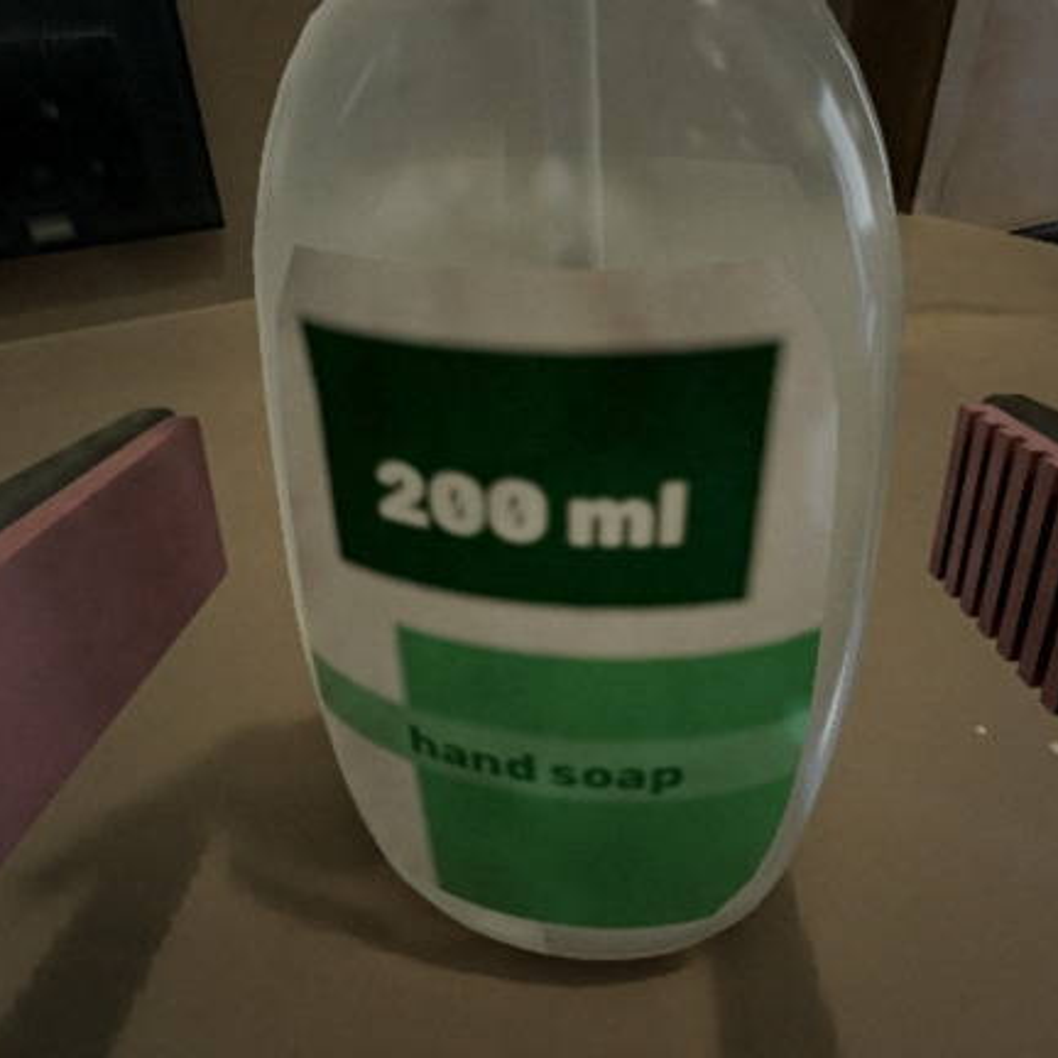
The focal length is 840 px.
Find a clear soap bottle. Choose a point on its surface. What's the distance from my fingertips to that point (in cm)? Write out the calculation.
Where the fingertips would meet: pixel (569, 452), depth ≈ 10.6 cm
Clear soap bottle: pixel (615, 444), depth ≈ 6.8 cm
Forward = object depth - fingertip depth = 6.8 - 10.6 = -3.8 cm
Right of the fingertips ≈ 0.2 cm
Down from the fingertips ≈ 0.3 cm
Total distance = √(forward² + right² + down²) = √((-3.8)² + 0.2² + 0.3²) = 3.8 cm
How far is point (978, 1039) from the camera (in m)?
0.107
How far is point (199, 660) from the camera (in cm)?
17.2
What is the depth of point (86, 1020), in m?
0.112
